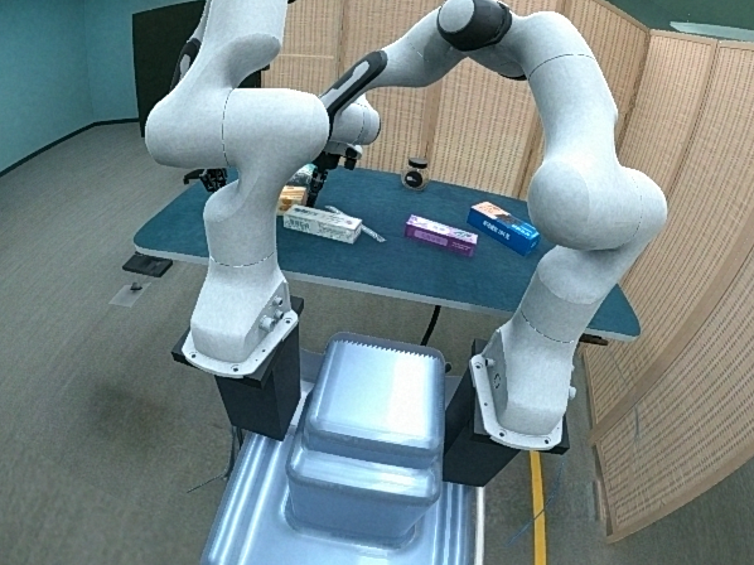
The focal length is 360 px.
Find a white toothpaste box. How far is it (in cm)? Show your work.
Position in the image: (317, 217)
Edges: (283, 213), (360, 232)
Apparent size = sqrt((360 - 283)**2 + (232 - 213)**2) = 79 px
True size ~ 20.1 cm
Distance = focal length * true size / apparent size = 360 * 20.1 / 79 = 91.6 cm
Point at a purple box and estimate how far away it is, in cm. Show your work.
Position in the image: (415, 232)
Edges: (406, 225), (475, 246)
Apparent size = sqrt((475 - 406)**2 + (246 - 225)**2) = 72 px
True size ~ 18.5 cm
Distance = focal length * true size / apparent size = 360 * 18.5 / 72 = 92.5 cm
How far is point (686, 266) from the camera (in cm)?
91.2
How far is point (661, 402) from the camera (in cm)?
91.8
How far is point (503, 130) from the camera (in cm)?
141.6
